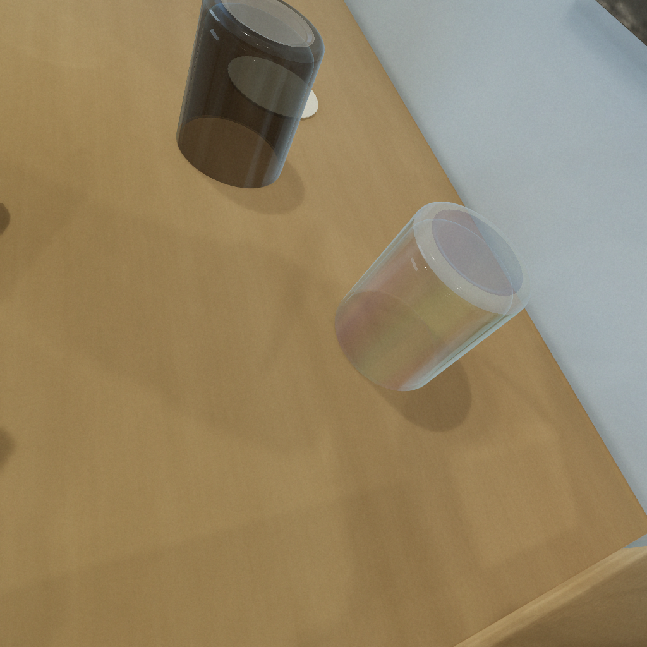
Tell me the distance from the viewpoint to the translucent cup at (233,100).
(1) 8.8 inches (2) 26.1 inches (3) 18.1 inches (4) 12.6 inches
(1) 8.8 inches
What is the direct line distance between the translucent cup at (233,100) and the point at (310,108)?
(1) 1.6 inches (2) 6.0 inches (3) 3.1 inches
(2) 6.0 inches
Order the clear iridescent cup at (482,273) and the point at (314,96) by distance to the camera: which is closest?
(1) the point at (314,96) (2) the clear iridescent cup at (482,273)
(2) the clear iridescent cup at (482,273)
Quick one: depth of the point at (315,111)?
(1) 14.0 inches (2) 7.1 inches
(1) 14.0 inches
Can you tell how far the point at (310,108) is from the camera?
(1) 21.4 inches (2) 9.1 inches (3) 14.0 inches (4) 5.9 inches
(3) 14.0 inches
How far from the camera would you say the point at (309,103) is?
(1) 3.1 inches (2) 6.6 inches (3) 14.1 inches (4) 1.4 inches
(3) 14.1 inches
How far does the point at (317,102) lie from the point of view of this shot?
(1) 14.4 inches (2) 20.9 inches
(1) 14.4 inches
